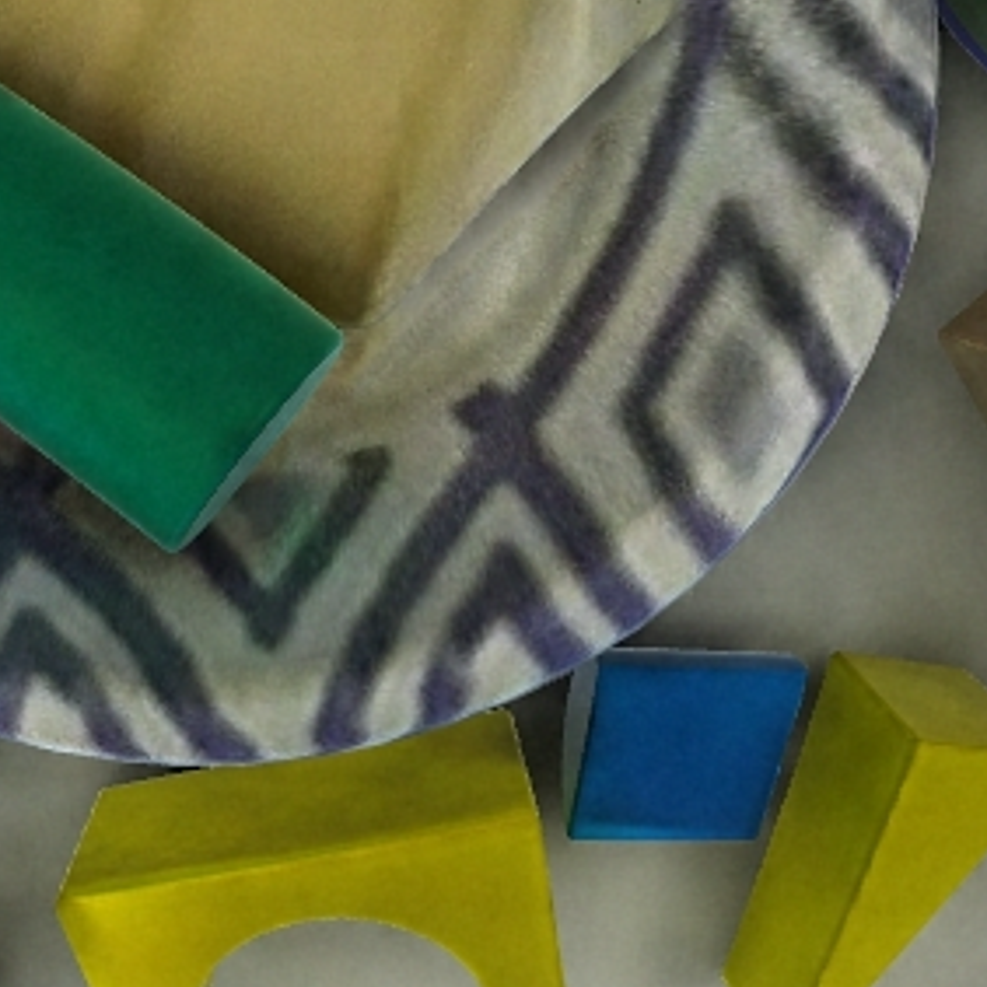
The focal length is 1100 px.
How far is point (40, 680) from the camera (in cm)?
11.2
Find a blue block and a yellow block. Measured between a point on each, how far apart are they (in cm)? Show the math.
Blue block: pixel (712, 775), depth ≈ 14.2 cm
Yellow block: pixel (229, 838), depth ≈ 13.6 cm
Difference across the image ≈ 6.4 cm
Depth difference = 14.2 - 13.6 = 0.6 cm
Total distance = sqrt(difference across the image^2 + depth difference^2) = sqrt(6.4^2 + 0.6^2) = 6.4 cm
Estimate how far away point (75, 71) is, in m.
0.11
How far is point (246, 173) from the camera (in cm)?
11.7
